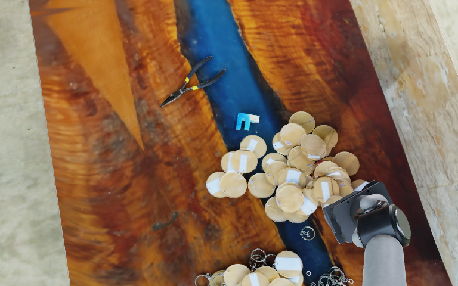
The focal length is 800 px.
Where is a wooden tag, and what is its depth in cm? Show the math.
Location: (328, 185)
Edge pixels: (313, 194), (336, 182)
Size in the image = √((336 - 313)² + (194 - 182)²) = 26 px
True size ≈ 5.0 cm
Distance = focal length · true size / size in the image = 800 · 5.0 / 26 = 153.8 cm
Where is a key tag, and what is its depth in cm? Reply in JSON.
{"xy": [234, 276], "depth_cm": 138.6}
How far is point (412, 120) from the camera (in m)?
1.907
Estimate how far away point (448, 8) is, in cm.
267.6
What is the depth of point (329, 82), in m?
1.598
